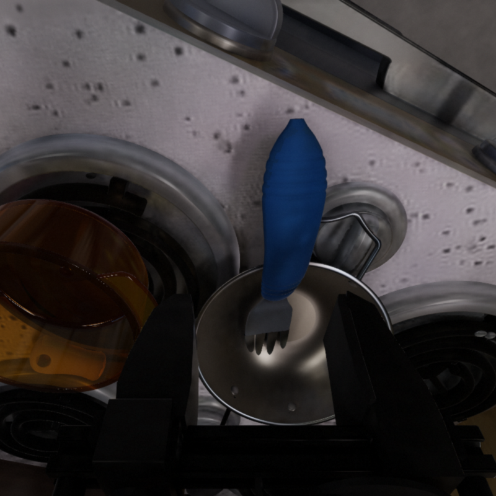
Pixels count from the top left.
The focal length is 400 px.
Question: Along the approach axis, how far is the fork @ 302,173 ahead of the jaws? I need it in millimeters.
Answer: The fork @ 302,173 lies ahead of the gripper tips, along the gripper axis, by 38 mm.

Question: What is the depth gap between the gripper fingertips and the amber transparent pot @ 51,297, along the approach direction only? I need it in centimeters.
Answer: Projected onto the approach axis, the distance from the fingertips to the amber transparent pot @ 51,297 comes to 5.2 cm.

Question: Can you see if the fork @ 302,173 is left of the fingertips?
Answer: no

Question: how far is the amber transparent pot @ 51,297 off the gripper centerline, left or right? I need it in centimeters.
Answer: The arm's lateral step to align the jaws with the amber transparent pot @ 51,297 is 9.9 cm to the left.

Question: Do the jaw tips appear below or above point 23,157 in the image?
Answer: The jaw tips appear below point 23,157 in the image.

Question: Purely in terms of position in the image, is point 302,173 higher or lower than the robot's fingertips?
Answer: Point 302,173 is higher in the image.

